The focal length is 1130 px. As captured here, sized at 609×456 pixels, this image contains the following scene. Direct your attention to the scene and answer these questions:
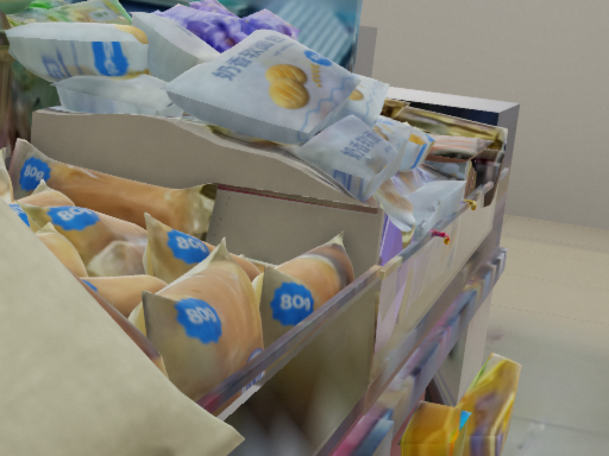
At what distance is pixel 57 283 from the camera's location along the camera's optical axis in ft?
1.201

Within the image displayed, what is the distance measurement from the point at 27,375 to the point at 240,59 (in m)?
0.499

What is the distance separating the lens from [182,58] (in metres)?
0.820

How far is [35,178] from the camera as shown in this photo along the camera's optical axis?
2.554ft

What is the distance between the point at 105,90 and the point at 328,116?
0.534 ft

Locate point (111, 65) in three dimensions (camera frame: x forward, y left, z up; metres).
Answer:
(0.822, 0.140, 0.118)

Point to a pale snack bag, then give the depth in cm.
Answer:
(244, 97), 79.1 cm

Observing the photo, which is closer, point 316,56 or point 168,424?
point 168,424

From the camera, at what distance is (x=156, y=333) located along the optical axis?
0.469m

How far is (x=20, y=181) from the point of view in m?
0.790

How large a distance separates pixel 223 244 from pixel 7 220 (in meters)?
0.229

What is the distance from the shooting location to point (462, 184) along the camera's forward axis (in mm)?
1062

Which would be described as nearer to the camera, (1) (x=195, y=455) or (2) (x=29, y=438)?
(2) (x=29, y=438)

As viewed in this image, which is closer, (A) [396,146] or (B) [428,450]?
(B) [428,450]

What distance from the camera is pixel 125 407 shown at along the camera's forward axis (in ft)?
1.146

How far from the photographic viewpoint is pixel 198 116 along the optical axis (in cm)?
80.5

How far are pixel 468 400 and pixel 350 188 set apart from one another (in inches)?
14.05

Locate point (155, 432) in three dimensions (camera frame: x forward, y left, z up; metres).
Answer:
(0.356, 0.047, -0.065)
